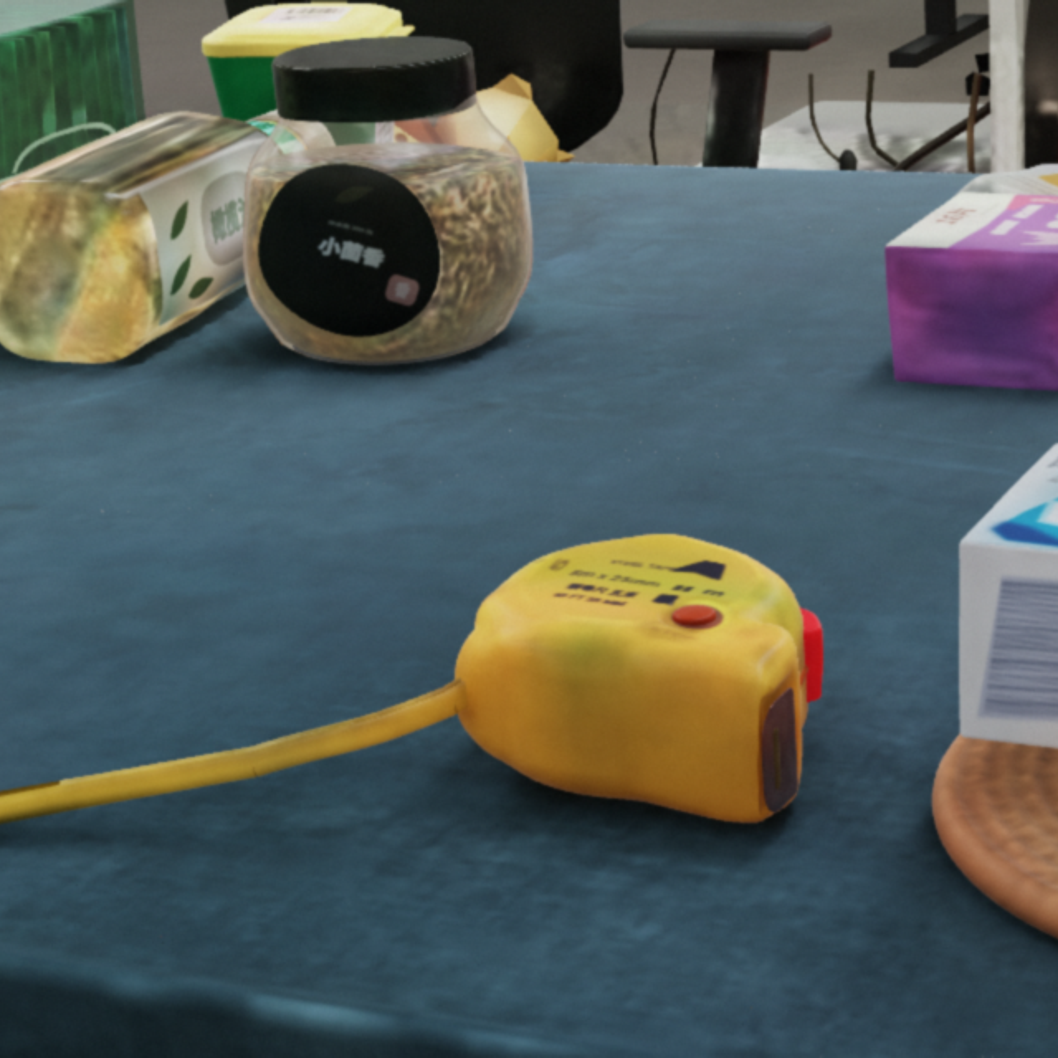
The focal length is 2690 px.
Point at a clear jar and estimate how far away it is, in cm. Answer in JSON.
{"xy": [369, 227], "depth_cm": 84.8}
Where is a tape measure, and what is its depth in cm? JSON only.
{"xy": [728, 691], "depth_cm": 52.1}
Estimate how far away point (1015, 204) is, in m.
0.856
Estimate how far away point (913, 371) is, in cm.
82.6
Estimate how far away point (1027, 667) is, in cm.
49.7
